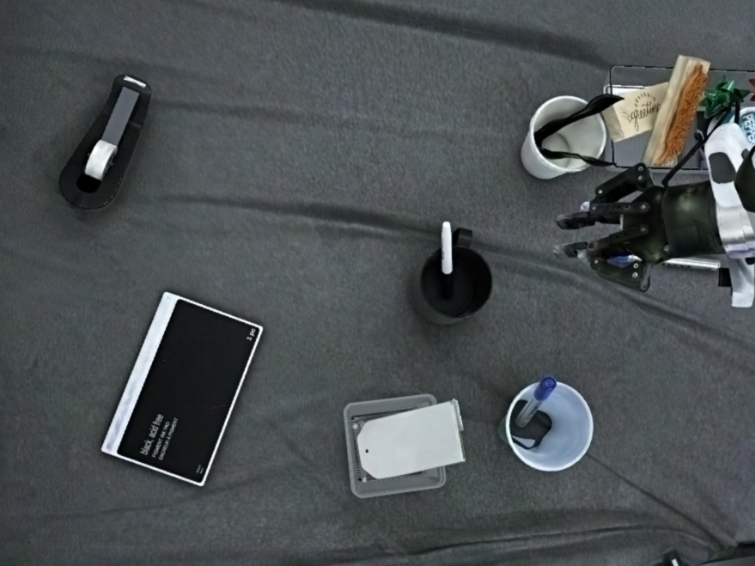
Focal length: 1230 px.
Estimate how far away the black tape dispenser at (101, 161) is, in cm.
138.6
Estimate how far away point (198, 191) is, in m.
1.443
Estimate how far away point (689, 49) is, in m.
1.575
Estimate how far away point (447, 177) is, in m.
1.499
